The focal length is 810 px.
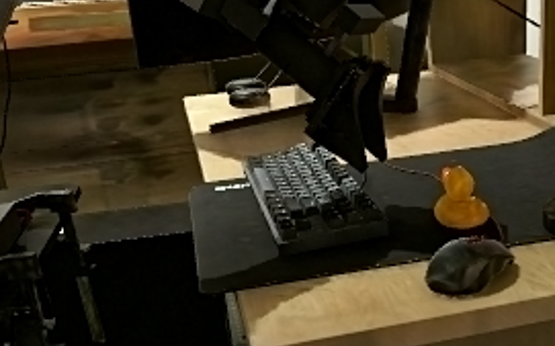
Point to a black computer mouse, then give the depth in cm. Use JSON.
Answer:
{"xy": [453, 279], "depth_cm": 79.9}

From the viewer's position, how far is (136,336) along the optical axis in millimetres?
2027

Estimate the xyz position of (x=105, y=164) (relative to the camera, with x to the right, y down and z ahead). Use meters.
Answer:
(-0.542, -0.018, 2.743)

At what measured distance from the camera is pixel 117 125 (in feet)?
8.907

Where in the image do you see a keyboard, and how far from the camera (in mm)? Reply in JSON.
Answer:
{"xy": [312, 201], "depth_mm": 1025}

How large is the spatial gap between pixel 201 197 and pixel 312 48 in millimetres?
295

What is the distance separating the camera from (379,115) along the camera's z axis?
1054 mm

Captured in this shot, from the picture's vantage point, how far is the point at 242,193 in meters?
1.183

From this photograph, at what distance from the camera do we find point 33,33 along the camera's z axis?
2.503m

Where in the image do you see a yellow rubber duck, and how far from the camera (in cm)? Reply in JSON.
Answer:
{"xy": [470, 215], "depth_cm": 95.0}

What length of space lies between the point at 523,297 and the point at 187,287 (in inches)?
51.78

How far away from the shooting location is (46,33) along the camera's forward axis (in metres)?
2.508

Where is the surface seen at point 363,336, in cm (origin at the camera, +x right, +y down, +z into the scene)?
(8.1, 15.5, 75.5)

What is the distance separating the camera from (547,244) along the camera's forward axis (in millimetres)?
898

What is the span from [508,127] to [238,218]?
571 mm

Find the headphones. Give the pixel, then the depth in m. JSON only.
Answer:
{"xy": [246, 97], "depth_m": 1.723}

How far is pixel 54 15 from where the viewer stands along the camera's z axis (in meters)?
2.499
